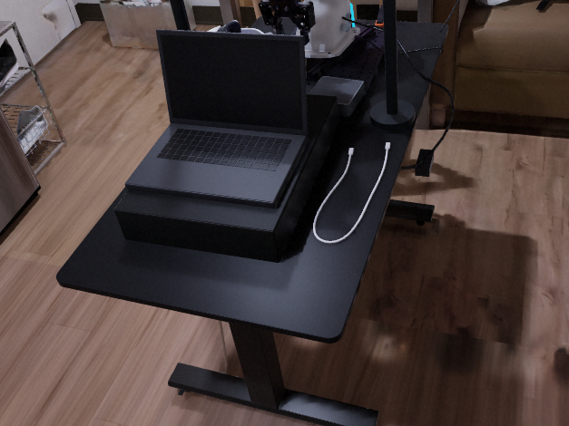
camera to pixel column 318, row 212 longer than camera to pixel column 51, row 217?
a: Yes b: No
b
How far does the camera sit from pixel column 211, row 103?
a: 2.49 m b: 1.46 m c: 4.26 m
b
If you measured from the camera, would the laptop at column 224, row 130 or pixel column 386, row 421 be closer?
a: pixel column 386, row 421 b: the laptop at column 224, row 130
b
Checking: how far is the laptop at column 224, row 130 from pixel column 51, row 217?
a: 1.47 m b: 12.21 m c: 2.98 m d: 6.03 m
a
How far is pixel column 318, row 212 to pixel column 561, row 269?
a: 1.13 m b: 2.48 m
a
How far into the scene is pixel column 561, row 269, counting from the camera?
a: 2.12 m b: 4.32 m
a
From where this photo was taken, how far away is pixel column 188, row 334?
a: 4.09 m b: 2.13 m
b
Looking at this photo, what's the depth of pixel column 551, row 272?
a: 4.63 m b: 2.12 m c: 0.97 m d: 0.44 m
b
